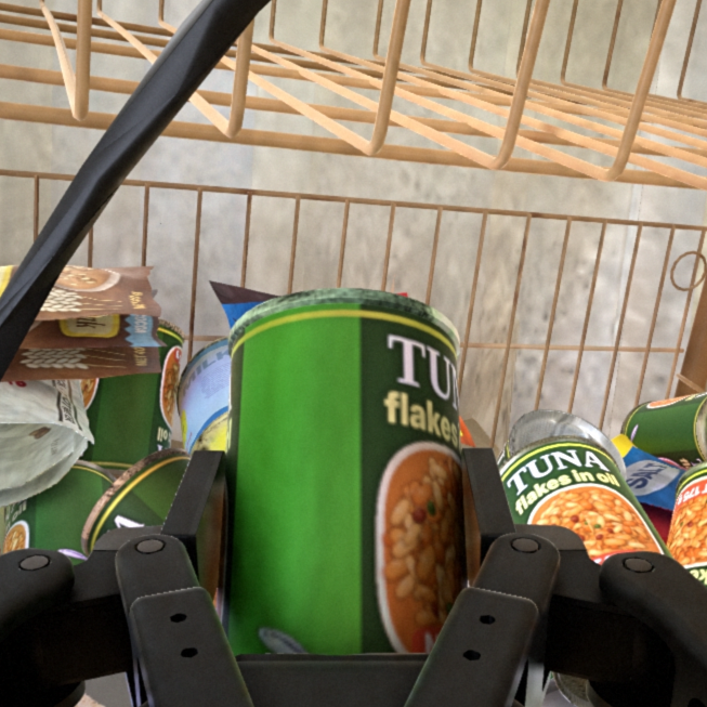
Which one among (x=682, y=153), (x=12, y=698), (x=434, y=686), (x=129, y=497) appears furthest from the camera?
(x=129, y=497)

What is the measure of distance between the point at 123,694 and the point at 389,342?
7.42 inches

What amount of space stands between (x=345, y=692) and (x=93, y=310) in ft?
1.065

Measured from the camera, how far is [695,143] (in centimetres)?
33.1

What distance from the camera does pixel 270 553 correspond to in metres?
0.184

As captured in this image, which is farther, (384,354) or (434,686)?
(384,354)

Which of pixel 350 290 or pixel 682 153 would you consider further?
pixel 682 153

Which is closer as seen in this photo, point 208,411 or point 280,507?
point 280,507

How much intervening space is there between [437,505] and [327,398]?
3.0 centimetres

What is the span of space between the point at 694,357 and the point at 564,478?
375 millimetres

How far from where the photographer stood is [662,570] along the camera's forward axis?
159 mm

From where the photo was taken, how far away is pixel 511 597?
5.71 inches

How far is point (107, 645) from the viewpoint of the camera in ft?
0.541

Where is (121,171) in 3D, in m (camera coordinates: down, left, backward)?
(-0.024, 0.031, -0.131)

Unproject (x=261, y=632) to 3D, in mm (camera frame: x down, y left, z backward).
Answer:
(51, 17, -178)

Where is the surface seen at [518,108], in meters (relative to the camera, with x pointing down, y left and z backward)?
(-0.052, -0.035, -0.205)

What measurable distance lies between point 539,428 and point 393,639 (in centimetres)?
26.9

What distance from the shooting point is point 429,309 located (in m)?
0.210

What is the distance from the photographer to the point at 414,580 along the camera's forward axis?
0.596 feet

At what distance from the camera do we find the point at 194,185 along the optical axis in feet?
1.835

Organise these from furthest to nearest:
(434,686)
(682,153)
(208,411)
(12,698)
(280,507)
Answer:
(208,411)
(682,153)
(280,507)
(12,698)
(434,686)

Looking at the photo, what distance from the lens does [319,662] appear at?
14.1 centimetres

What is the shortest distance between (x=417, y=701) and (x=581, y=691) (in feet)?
0.697
